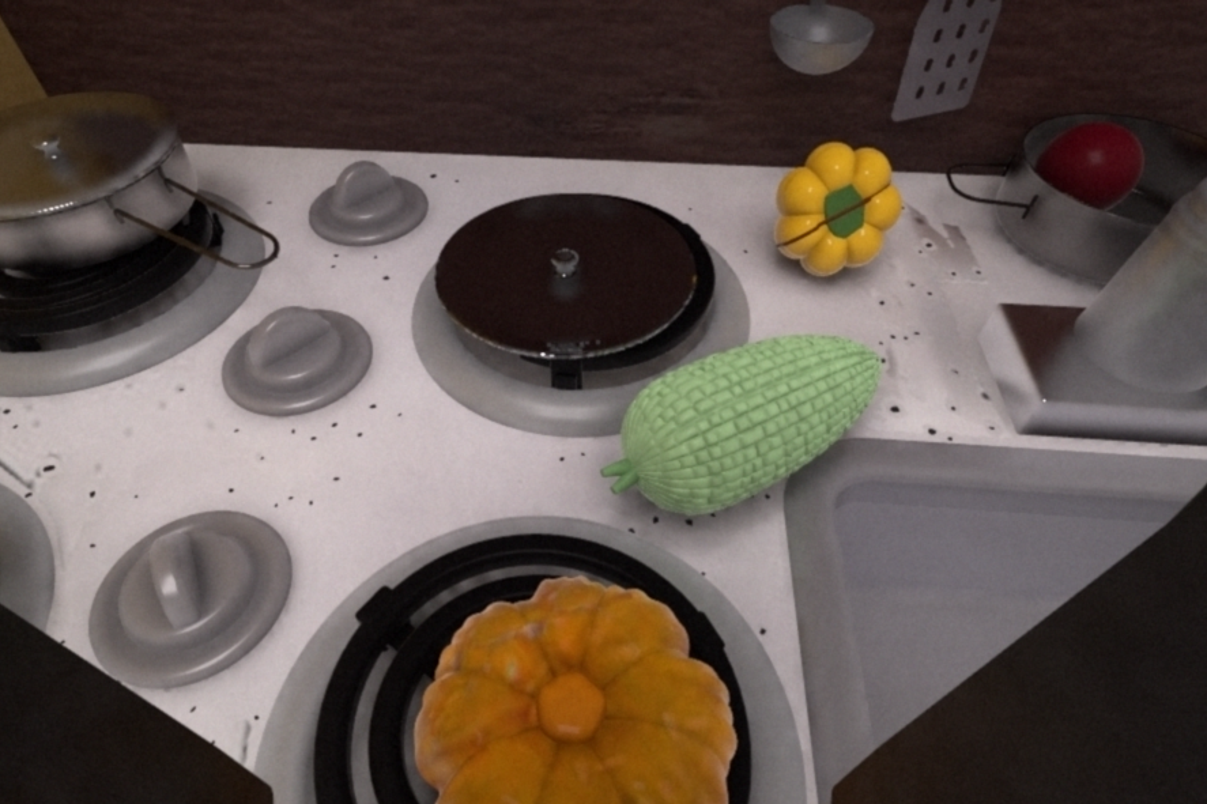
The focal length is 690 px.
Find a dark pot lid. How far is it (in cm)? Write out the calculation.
Location: (539, 257)
Opposite edges: (434, 275), (695, 275)
Size in the image = 695 - 434 = 261 px
Actual size ≈ 9.2 cm
Distance = focal length * actual size / size in the image = 690 * 9.2 / 261 = 24.3 cm
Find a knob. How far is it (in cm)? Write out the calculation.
Location: (297, 346)
Opposite edges: (223, 361), (371, 361)
Size in the image = 371 - 223 = 148 px
Actual size ≈ 5.3 cm
Distance = focal length * actual size / size in the image = 690 * 5.3 / 148 = 24.7 cm
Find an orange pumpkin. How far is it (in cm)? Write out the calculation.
Location: (576, 733)
Opposite edges: (415, 723), (731, 723)
Size in the image = 731 - 415 = 316 px
Actual size ≈ 5.3 cm
Distance = focal length * actual size / size in the image = 690 * 5.3 / 316 = 11.6 cm
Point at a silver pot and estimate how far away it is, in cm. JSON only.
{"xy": [46, 249], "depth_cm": 23.9}
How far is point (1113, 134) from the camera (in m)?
0.27
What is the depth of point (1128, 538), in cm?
22.7
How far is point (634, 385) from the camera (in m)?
0.23
